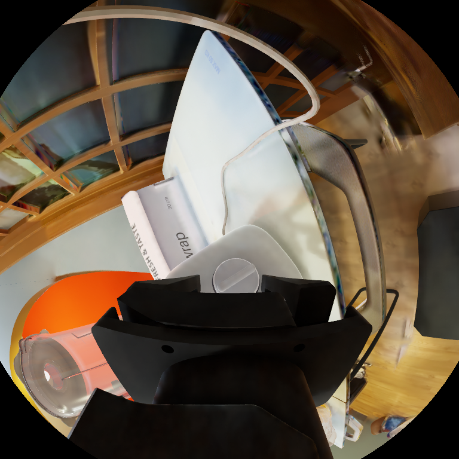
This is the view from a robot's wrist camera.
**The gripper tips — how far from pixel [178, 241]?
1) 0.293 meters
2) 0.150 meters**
1

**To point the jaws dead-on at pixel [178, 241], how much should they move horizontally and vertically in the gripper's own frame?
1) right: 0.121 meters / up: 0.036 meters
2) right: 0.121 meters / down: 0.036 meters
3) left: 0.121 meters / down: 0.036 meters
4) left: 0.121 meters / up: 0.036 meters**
3

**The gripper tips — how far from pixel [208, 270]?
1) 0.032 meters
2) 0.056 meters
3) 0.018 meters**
1

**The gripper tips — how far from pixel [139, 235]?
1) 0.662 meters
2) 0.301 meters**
2

